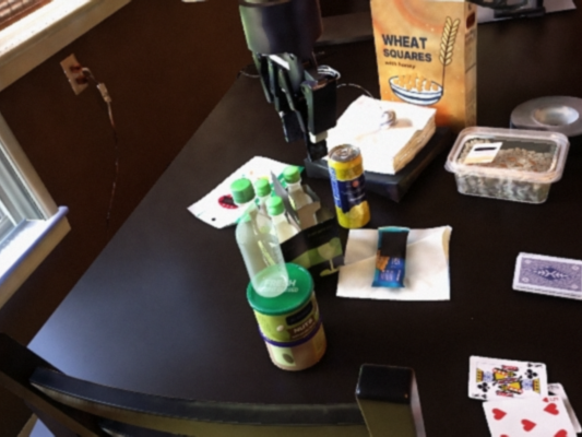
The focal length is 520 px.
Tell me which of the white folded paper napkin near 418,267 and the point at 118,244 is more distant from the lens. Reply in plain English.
Given the white folded paper napkin near 418,267 and the point at 118,244, the farther one from the lens is the point at 118,244.
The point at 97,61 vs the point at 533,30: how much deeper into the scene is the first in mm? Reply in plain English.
The point at 97,61 is farther from the camera than the point at 533,30 by 366 millimeters.
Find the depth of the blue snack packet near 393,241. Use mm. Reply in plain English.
In camera coordinates, the blue snack packet near 393,241 has a depth of 855 millimeters.
